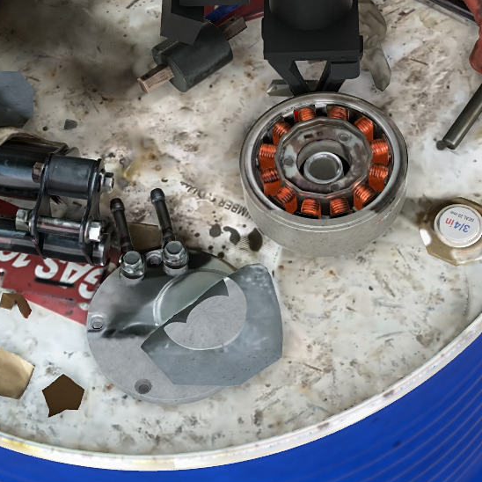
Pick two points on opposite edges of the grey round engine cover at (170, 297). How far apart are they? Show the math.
Physical size ≈ 10.3 cm
Endpoints: (101, 284), (245, 313)
Size in pixels = √((245 - 101)² + (313 - 284)²) = 147 px
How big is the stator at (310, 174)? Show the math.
Physical size ≈ 11.4 cm
Endpoints: (240, 174), (407, 174)
Size in pixels = 407 - 240 = 167 px
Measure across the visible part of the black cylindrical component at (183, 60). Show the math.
Physical size ≈ 9.4 cm
Endpoints: (140, 87), (245, 22)
Size in pixels = √((245 - 140)² + (87 - 22)²) = 123 px
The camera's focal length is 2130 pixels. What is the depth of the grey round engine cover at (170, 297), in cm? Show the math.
Depth = focal length × physical size / size in pixels = 2130 × 10.3 / 147 = 149.2 cm
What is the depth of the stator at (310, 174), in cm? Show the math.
Depth = focal length × physical size / size in pixels = 2130 × 11.4 / 167 = 145.4 cm
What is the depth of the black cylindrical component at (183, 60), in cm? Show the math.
Depth = focal length × physical size / size in pixels = 2130 × 9.4 / 123 = 162.8 cm
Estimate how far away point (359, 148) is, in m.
1.475
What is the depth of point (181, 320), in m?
1.448
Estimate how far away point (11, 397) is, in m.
1.435
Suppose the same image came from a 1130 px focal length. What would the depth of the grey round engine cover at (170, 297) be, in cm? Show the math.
Depth = focal length × physical size / size in pixels = 1130 × 10.3 / 147 = 79.2 cm
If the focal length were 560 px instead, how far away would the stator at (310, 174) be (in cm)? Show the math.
Depth = focal length × physical size / size in pixels = 560 × 11.4 / 167 = 38.2 cm
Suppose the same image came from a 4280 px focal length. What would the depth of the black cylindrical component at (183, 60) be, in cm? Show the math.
Depth = focal length × physical size / size in pixels = 4280 × 9.4 / 123 = 327.1 cm
